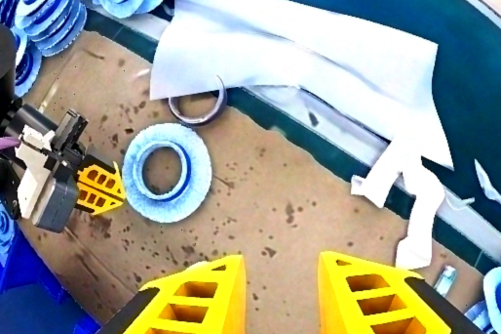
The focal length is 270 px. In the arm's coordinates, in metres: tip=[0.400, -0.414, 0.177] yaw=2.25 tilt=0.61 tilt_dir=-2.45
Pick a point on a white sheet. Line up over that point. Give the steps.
White sheet: pixel (366, 73)
Spot straight below the gripper: (280, 223)
Offset right in the picture ~ 0.130 m
Offset up in the picture ~ 0.196 m
Picture right, in the arm's axes = (cos(yaw), sin(yaw)) = (cos(2.25), sin(2.25)) = (-0.628, 0.778)
Picture up, in the arm's axes = (-sin(yaw), cos(yaw)) = (-0.778, -0.628)
Move = offset right * picture right + offset up * picture up = 0.130 * (-0.628, 0.778) + 0.196 * (-0.778, -0.628) = (-0.234, -0.022) m
New position = tip + move = (0.400, -0.414) + (-0.234, -0.022) = (0.166, -0.436) m
Length of the move = sqrt((-0.234)**2 + (-0.022)**2) = 0.235 m
Lined up before the move (within 0.02 m)? 0.235 >= 0.02, so no
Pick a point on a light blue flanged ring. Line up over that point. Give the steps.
Light blue flanged ring: pixel (196, 162)
Spot straight below the gripper: (280, 223)
Offset right in the picture ~ -0.104 m
Offset up in the picture ~ 0.078 m
Picture right, in the arm's axes = (cos(yaw), sin(yaw)) = (cos(2.25), sin(2.25)) = (-0.628, 0.778)
Picture up, in the arm's axes = (-sin(yaw), cos(yaw)) = (-0.778, -0.628)
Move = offset right * picture right + offset up * picture up = -0.104 * (-0.628, 0.778) + 0.078 * (-0.778, -0.628) = (0.005, -0.130) m
New position = tip + move = (0.400, -0.414) + (0.005, -0.130) = (0.405, -0.544) m
Length of the move = sqrt(0.005**2 + (-0.130)**2) = 0.130 m
Lined up before the move (within 0.02 m)? 0.130 >= 0.02, so no
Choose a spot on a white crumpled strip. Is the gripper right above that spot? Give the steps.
White crumpled strip: pixel (413, 172)
Spot straight below the gripper: (280, 223)
Offset right in the picture ~ 0.177 m
Offset up in the picture ~ 0.054 m
Picture right, in the arm's axes = (cos(yaw), sin(yaw)) = (cos(2.25), sin(2.25)) = (-0.628, 0.778)
Picture up, in the arm's axes = (-sin(yaw), cos(yaw)) = (-0.778, -0.628)
Move = offset right * picture right + offset up * picture up = 0.177 * (-0.628, 0.778) + 0.054 * (-0.778, -0.628) = (-0.153, 0.104) m
New position = tip + move = (0.400, -0.414) + (-0.153, 0.104) = (0.247, -0.310) m
Length of the move = sqrt((-0.153)**2 + 0.104**2) = 0.185 m
Lined up (within 0.02 m)? 0.185 >= 0.02, so no
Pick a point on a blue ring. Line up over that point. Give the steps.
Blue ring: pixel (495, 293)
Spot straight below the gripper: (280, 223)
Offset right in the picture ~ 0.317 m
Offset up in the picture ~ -0.135 m
Picture right, in the arm's axes = (cos(yaw), sin(yaw)) = (cos(2.25), sin(2.25)) = (-0.628, 0.778)
Picture up, in the arm's axes = (-sin(yaw), cos(yaw)) = (-0.778, -0.628)
Move = offset right * picture right + offset up * picture up = 0.317 * (-0.628, 0.778) + (-0.135) * (-0.778, -0.628) = (-0.094, 0.331) m
New position = tip + move = (0.400, -0.414) + (-0.094, 0.331) = (0.306, -0.083) m
Length of the move = sqrt((-0.094)**2 + 0.331**2) = 0.344 m
Lined up before the move (within 0.02 m)? 0.344 >= 0.02, so no
